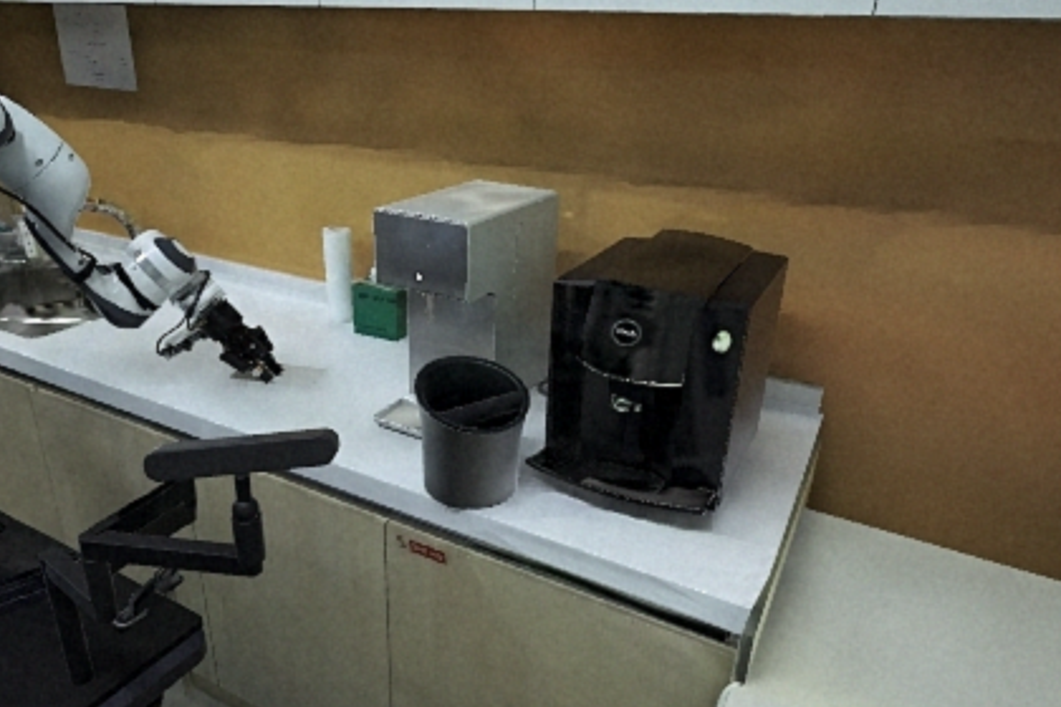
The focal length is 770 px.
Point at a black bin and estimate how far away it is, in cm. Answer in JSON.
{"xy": [478, 397], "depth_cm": 121.1}
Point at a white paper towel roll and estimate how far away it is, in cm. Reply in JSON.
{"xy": [337, 271], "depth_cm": 176.0}
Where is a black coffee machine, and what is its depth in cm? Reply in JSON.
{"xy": [627, 420], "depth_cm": 116.6}
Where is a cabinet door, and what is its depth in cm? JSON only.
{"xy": [324, 614], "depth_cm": 141.5}
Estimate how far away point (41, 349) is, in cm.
161.8
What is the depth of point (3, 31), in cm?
222.8
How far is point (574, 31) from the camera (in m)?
1.433
